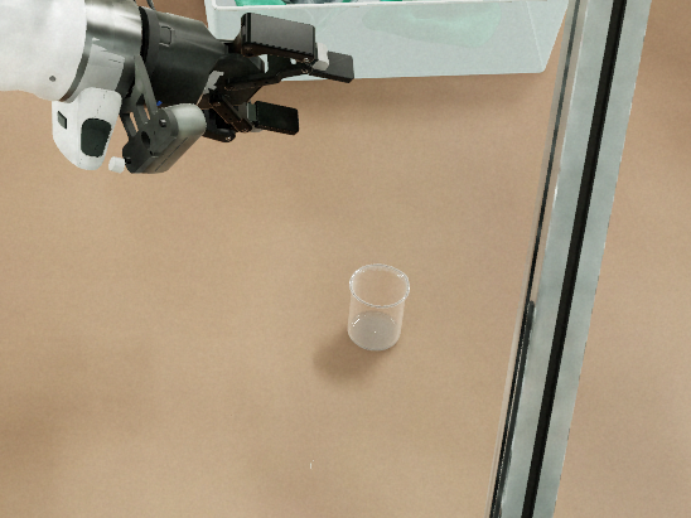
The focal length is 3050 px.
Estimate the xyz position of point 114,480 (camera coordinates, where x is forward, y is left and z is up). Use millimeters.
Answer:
(2409, 183, -176)

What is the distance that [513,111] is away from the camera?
274.6 cm

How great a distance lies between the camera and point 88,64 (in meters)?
2.260

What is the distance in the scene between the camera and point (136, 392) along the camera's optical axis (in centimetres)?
247.6

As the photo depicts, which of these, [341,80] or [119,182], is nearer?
[341,80]

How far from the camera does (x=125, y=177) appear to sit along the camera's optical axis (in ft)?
8.689

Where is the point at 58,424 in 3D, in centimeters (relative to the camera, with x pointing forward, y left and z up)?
(244.6, 23.0, -13.3)

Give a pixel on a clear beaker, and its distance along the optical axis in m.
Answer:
(380,319), 2.496 m

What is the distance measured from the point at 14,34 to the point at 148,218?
41.2cm

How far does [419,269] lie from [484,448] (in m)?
0.204

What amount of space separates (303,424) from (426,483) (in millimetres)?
114

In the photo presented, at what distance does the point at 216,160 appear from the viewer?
8.765 ft

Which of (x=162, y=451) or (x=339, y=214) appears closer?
(x=162, y=451)

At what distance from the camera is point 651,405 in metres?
2.510

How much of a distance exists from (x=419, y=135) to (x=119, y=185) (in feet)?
0.906

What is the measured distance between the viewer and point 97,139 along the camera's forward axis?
7.537ft

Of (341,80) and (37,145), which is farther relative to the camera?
(37,145)

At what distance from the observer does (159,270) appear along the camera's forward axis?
257.4cm
